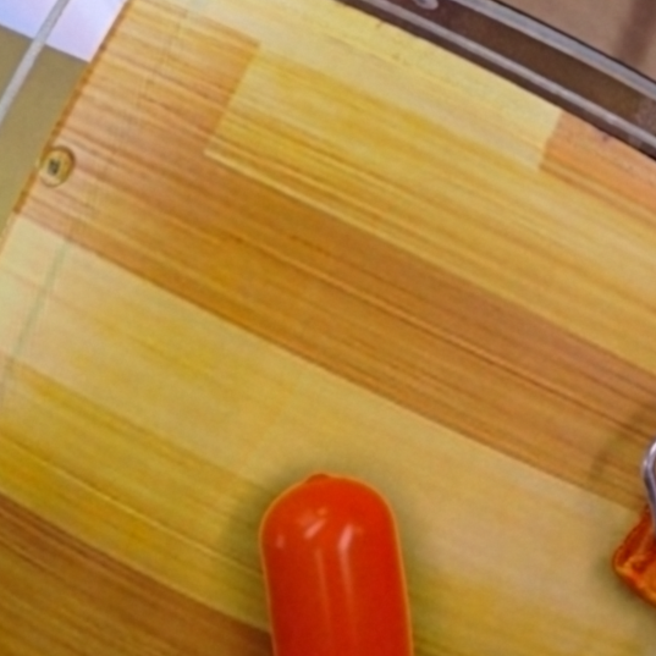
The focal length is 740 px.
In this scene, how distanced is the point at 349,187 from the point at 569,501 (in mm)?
85

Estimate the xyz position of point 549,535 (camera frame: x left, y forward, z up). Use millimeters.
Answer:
(-49, 157, -47)

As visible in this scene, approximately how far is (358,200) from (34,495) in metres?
0.098

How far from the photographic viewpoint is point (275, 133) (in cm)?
15.8

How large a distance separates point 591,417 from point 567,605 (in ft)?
0.145

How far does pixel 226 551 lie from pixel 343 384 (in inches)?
1.77

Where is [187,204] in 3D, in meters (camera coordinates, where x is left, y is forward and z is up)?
(0.031, 0.158, 0.027)

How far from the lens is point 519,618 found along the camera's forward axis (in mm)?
157

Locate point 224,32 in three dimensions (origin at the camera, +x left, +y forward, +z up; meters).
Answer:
(0.024, 0.158, 0.067)

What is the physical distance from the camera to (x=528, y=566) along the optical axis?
0.514 ft

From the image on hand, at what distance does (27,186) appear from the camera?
6.20 inches

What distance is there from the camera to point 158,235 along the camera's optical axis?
15.7cm

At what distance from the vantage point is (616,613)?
0.514ft

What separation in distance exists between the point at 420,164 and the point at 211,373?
0.064m

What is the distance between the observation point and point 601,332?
15.8 centimetres

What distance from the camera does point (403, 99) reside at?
15.8cm

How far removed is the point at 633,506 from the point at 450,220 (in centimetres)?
7.8

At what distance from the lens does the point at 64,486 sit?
15.7 cm
